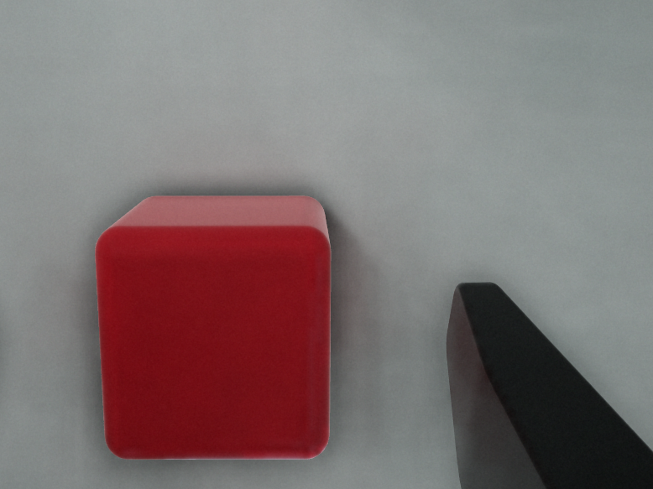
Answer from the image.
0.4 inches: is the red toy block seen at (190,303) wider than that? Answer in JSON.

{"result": true}

